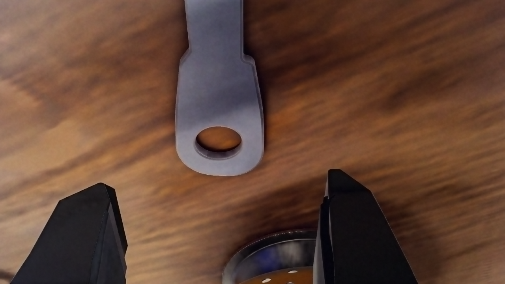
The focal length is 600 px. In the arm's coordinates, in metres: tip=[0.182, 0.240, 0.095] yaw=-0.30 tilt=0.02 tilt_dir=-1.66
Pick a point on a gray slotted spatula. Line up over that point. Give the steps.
Gray slotted spatula: pixel (221, 61)
Going straight down, the gripper lands at: (225, 107)
Gap right in the image ≈ -0.001 m
Gap up in the image ≈ 0.013 m
Image right, in the arm's axes = (cos(yaw), sin(yaw)) = (cos(-0.30), sin(-0.30)) = (0.955, -0.296)
Image up, in the arm's axes = (-sin(yaw), cos(yaw)) = (0.296, 0.955)
Move = gap right × image right + gap up × image up = -0.001 × (0.955, -0.296) + 0.013 × (0.296, 0.955) = (0.003, 0.013) m
Goal = tip + move = (0.182, 0.240) + (0.003, 0.013) = (0.185, 0.253) m
Length of the move = √(0.003² + 0.013²) = 0.013 m
Lined up already (within 0.02 m)? 0.013 < 0.02, so yes
